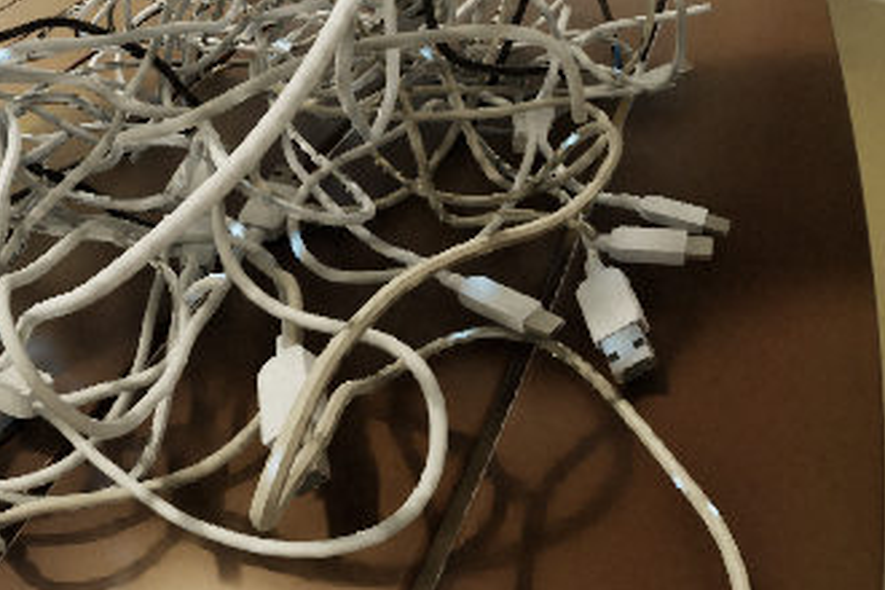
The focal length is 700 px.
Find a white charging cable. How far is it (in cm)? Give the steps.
Position in the image: (599, 307)
Endpoints: (587, 324), (637, 301)
Size in the image = √((637 - 587)² + (324 - 301)²) = 55 px
Real size ≈ 1.2 cm
Depth = focal length × real size / size in the image = 700 × 1.2 / 55 = 15.3 cm
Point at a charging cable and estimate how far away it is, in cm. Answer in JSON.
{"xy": [661, 242], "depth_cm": 15.8}
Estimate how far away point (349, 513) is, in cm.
12.0
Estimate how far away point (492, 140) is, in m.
0.218
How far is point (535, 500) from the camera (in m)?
0.122
